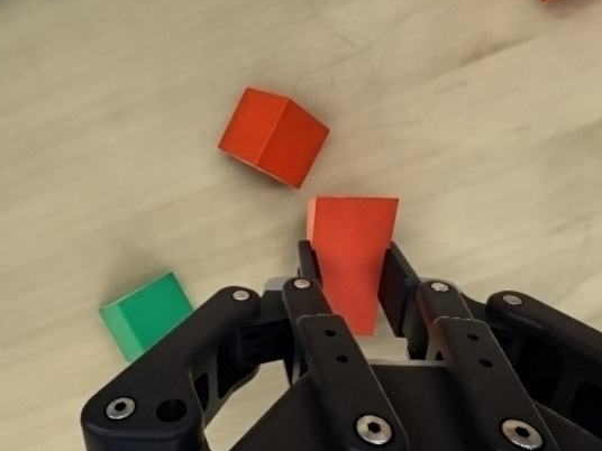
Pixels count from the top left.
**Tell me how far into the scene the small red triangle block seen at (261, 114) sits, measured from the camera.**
about 16.5 cm

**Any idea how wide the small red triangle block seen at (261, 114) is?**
about 4.0 cm

